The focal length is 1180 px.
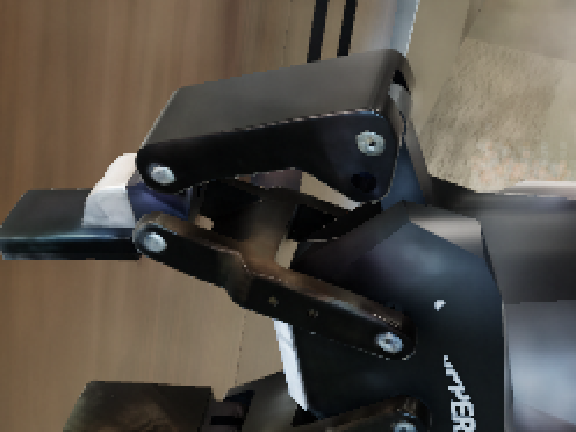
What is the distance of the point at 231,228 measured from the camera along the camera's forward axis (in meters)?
0.28

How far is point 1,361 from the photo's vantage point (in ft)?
1.88

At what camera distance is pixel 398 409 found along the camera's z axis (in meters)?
0.28

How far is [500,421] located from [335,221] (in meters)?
0.06

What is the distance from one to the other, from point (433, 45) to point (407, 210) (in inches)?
57.19

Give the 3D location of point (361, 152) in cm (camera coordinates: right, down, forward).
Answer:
(1.5, -1.3, 24.3)

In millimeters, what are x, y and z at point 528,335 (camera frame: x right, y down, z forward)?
(48, 24, 244)

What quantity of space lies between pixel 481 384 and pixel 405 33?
4.047 feet

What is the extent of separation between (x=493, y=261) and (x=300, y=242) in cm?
5.1

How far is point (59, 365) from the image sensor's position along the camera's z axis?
2.149 ft

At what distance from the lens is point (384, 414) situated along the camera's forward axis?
279 mm

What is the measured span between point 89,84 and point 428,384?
0.34 meters

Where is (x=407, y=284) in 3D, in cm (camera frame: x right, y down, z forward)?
(2.6, 1.5, 26.4)

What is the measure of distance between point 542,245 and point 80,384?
49.2cm

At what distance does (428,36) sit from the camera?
63.13 inches

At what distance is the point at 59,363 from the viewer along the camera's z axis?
654 mm

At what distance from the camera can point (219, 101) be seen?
0.859 ft

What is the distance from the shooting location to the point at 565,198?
25.8 centimetres
